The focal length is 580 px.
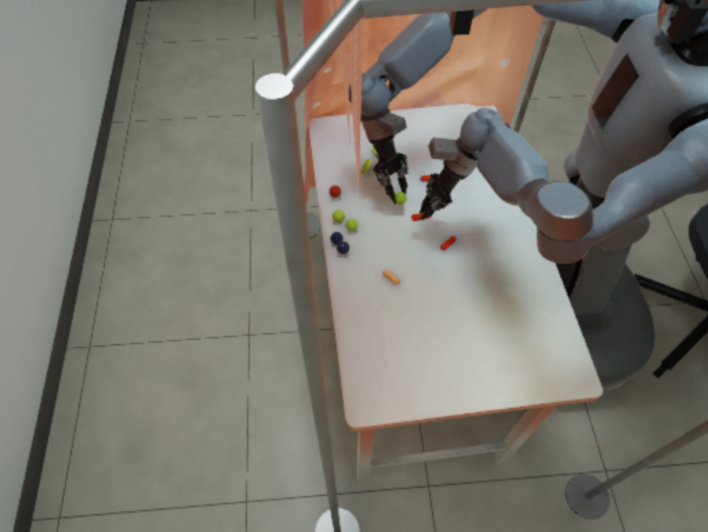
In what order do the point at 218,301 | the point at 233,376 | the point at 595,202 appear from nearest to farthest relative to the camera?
the point at 595,202
the point at 233,376
the point at 218,301

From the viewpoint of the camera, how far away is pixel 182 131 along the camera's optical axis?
2784mm

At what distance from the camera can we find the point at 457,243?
60.69 inches

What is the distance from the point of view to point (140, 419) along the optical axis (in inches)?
80.11

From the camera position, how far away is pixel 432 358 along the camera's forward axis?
1.366 meters

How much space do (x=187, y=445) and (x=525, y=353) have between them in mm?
1226

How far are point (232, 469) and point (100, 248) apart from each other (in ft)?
3.644

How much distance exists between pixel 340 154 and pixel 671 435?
1.496 metres

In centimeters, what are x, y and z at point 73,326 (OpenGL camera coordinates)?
(-108.1, -23.4, -222.6)

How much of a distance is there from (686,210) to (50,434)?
2698mm

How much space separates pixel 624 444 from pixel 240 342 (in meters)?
1.413

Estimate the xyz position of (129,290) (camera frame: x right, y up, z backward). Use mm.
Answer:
(-901, -99, -2312)

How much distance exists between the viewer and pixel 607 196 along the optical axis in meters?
1.029

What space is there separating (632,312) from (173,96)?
2327 mm

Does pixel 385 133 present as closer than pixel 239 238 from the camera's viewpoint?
Yes

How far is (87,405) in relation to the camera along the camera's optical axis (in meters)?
2.061

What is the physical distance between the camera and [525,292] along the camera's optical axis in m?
1.463

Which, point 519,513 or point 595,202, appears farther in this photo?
point 519,513

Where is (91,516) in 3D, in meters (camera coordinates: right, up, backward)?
(-0.846, -0.806, -1.866)

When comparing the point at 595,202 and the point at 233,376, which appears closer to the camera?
the point at 595,202

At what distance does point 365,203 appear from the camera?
5.292 ft

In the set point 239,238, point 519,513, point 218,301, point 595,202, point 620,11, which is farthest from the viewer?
point 239,238

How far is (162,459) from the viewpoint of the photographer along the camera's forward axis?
6.437 feet
